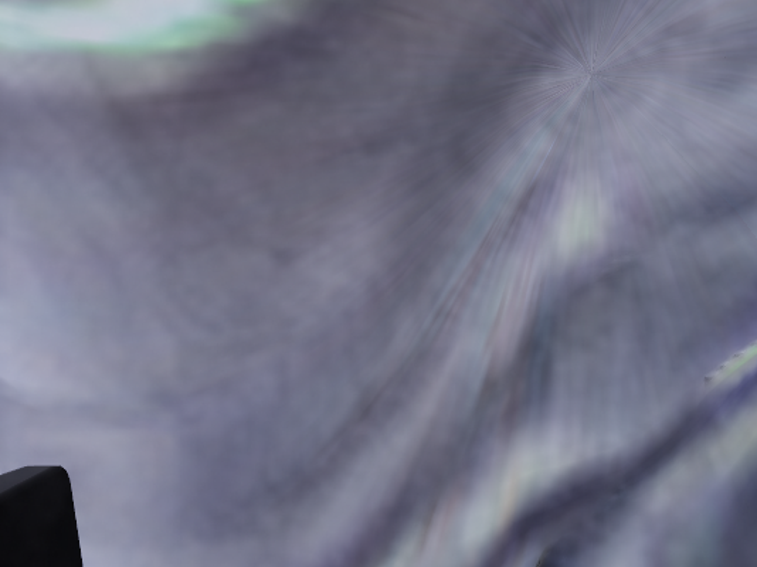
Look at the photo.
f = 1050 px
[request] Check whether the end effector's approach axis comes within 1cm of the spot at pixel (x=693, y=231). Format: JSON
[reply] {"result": false}
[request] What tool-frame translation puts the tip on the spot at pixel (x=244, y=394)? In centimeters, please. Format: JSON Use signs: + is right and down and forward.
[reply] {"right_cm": -1.9, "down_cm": -0.2, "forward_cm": 1.9}
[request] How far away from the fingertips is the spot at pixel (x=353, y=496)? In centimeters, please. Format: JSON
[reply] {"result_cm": 2.7}
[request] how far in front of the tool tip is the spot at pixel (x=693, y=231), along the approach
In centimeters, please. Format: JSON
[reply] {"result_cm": 4.3}
